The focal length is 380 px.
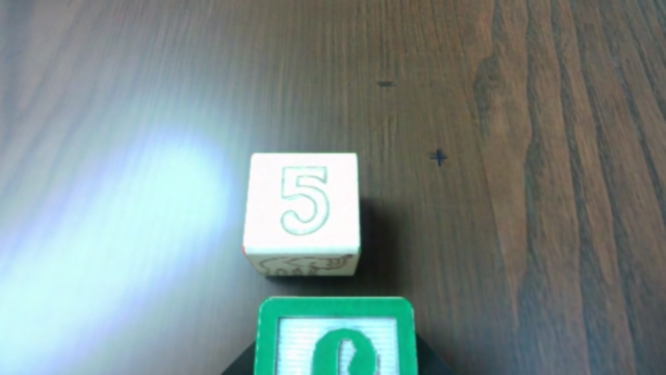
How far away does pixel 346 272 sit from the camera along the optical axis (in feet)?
0.383

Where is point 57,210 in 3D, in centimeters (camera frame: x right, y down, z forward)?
(-9.6, 0.8, 13.2)

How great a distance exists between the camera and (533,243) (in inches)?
5.06

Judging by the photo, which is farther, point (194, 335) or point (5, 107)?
point (5, 107)

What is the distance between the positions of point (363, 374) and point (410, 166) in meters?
0.086

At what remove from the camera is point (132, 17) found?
171 millimetres

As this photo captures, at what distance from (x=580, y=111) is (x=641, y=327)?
0.266 ft

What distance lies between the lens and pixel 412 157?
0.466 feet

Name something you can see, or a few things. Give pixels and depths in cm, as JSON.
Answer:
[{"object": "block", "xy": [297, 195], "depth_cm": 10.2}]

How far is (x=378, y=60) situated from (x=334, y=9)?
0.116ft

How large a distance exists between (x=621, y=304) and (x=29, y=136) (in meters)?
0.216

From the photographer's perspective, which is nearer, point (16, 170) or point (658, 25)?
point (16, 170)

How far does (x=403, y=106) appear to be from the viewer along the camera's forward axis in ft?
0.497

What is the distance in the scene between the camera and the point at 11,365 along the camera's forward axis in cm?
11.2

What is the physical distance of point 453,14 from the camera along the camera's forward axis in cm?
17.3

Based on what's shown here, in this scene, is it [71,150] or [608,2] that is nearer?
[71,150]

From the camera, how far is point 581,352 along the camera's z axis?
115 mm

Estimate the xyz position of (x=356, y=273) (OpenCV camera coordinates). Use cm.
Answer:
(0.8, 2.8, 12.4)
